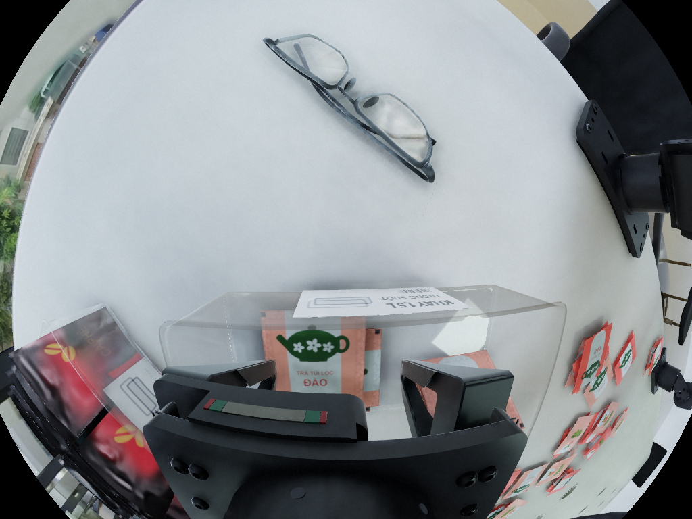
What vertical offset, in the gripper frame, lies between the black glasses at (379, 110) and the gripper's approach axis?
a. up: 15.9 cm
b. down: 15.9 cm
a
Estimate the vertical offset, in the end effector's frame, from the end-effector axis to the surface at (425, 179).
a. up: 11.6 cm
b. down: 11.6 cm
a
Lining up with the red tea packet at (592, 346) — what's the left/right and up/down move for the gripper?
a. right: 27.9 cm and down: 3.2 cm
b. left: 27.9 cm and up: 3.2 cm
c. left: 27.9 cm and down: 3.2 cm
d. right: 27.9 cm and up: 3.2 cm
a
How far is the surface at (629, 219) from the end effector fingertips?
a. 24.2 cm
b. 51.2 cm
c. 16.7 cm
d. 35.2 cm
d
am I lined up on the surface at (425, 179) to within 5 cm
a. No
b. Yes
a
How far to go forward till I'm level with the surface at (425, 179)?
1.2 cm
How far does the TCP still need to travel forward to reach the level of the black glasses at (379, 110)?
0.6 cm
